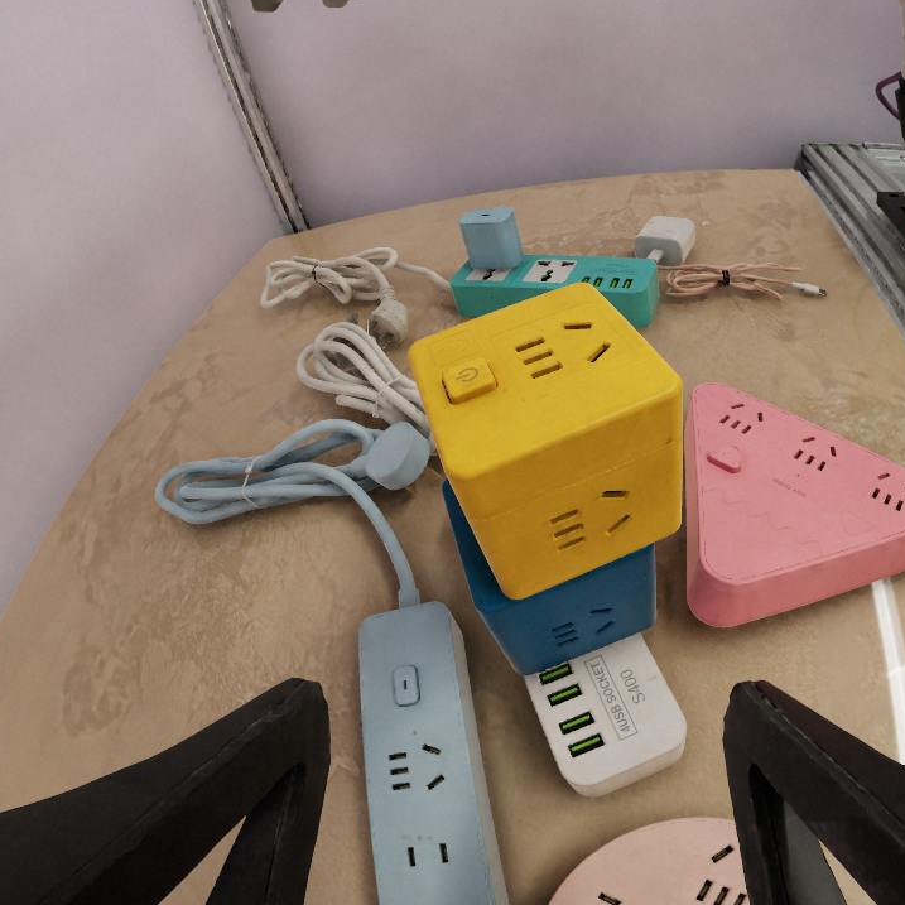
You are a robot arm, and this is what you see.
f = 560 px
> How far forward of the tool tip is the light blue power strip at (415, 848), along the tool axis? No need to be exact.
0.04 m along the approach axis.
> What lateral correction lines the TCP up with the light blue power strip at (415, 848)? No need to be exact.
It comes to 0.04 m to the left.
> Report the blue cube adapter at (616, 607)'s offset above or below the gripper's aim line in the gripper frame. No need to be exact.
Go 0.04 m down.
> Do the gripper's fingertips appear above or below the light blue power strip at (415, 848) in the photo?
The gripper's fingertips appear above the light blue power strip at (415, 848) in the photo.
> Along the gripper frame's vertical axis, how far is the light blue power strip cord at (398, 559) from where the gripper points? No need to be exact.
Move 0.07 m down.
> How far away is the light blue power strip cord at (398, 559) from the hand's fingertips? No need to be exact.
It measures 0.20 m.
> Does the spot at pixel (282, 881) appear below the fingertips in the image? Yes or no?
Yes.
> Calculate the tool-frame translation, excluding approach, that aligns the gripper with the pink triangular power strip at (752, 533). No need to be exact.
Shift 0.09 m to the right and 0.03 m down.
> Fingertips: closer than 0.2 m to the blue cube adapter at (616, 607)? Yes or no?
Yes
